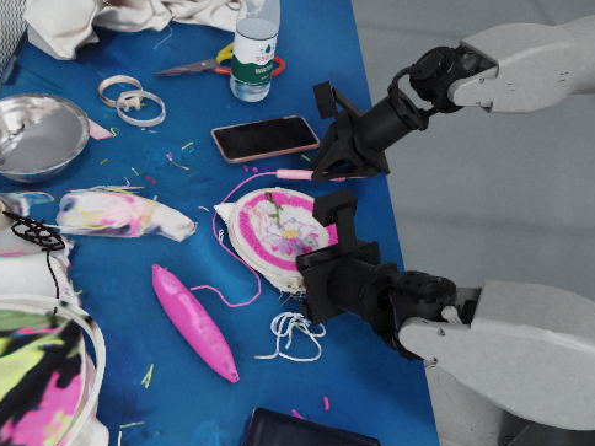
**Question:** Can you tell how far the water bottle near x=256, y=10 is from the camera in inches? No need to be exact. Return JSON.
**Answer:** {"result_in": 36}

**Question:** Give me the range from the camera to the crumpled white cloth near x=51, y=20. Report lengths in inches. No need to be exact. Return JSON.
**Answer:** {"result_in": 40}

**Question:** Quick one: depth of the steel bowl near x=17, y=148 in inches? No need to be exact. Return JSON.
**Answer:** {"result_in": 34}

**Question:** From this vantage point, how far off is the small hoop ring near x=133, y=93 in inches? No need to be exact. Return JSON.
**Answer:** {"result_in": 38}

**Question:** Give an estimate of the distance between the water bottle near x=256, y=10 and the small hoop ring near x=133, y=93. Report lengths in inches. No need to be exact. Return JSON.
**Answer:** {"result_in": 9}

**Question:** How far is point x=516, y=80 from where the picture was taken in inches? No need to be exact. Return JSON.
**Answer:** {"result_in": 30}

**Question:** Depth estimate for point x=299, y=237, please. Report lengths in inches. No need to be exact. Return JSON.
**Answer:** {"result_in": 32}

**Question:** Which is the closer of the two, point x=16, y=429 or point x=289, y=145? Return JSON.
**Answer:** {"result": "point x=16, y=429"}

